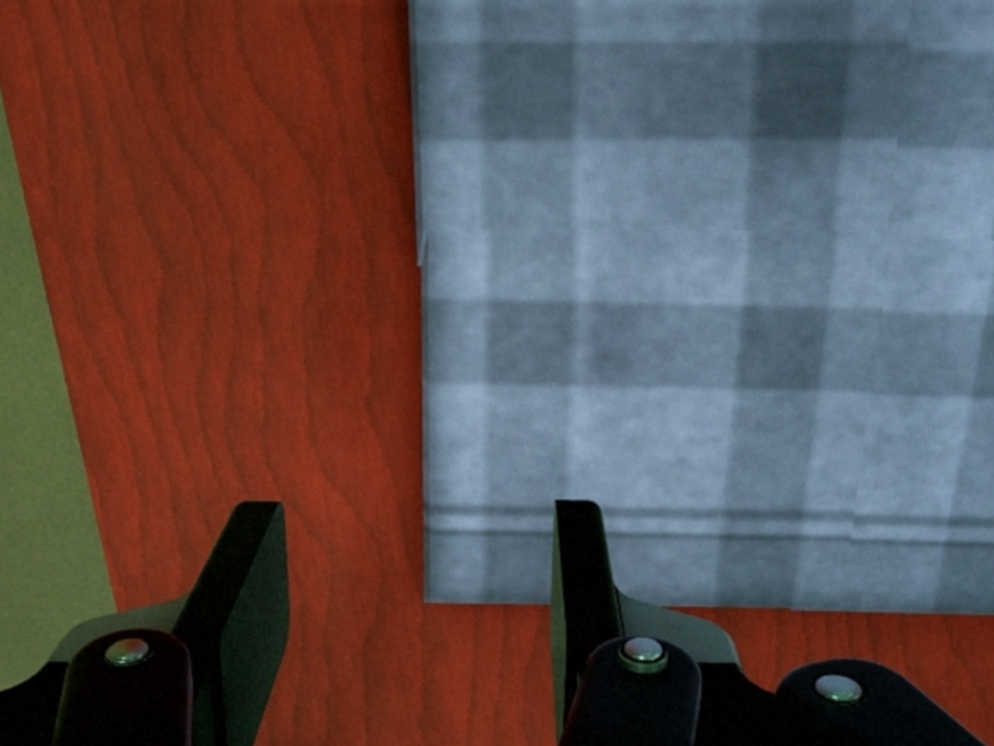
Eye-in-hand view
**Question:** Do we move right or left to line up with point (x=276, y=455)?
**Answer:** Left

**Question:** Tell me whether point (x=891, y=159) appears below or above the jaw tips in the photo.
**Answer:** Above

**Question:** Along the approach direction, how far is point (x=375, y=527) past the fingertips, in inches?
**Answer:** 1.4 in

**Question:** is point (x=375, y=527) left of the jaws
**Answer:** Yes

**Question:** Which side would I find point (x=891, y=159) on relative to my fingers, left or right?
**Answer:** Right

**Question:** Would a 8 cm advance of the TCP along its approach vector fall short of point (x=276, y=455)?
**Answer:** No

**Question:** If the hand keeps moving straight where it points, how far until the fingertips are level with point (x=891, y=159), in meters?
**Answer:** 0.029 m

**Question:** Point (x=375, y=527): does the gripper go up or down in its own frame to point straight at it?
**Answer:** Down

